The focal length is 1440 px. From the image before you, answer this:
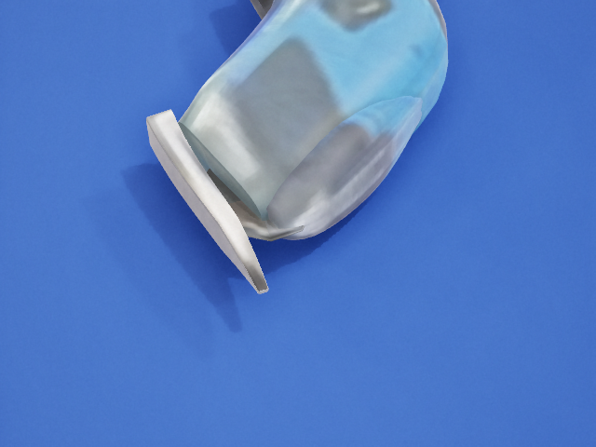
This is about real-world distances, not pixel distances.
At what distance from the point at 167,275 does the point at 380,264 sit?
5.6cm

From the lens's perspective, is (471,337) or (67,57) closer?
(471,337)

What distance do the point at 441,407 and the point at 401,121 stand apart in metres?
0.080

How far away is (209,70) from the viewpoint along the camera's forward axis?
0.432 meters

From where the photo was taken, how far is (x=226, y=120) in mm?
373

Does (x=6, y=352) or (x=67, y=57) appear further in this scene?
(x=67, y=57)

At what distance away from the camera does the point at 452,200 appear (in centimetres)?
39.5

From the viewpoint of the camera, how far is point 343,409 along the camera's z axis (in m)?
0.347

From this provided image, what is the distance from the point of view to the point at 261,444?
340 mm

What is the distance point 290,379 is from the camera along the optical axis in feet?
1.158

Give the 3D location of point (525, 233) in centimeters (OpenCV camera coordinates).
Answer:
(6.1, 0.3, 38.7)

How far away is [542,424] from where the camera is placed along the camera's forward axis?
34.4cm

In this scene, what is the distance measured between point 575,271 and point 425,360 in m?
0.051

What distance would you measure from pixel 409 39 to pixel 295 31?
3.1 centimetres

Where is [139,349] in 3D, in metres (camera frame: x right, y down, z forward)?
(-0.040, 0.031, 0.359)

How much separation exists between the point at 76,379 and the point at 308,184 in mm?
75

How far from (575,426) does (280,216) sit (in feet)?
0.289

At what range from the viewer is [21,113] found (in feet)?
1.374

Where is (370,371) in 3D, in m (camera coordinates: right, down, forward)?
(0.018, 0.036, 0.355)

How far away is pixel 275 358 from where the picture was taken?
357 mm

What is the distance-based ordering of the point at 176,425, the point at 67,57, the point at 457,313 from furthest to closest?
the point at 67,57 → the point at 457,313 → the point at 176,425

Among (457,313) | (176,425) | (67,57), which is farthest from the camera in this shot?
(67,57)
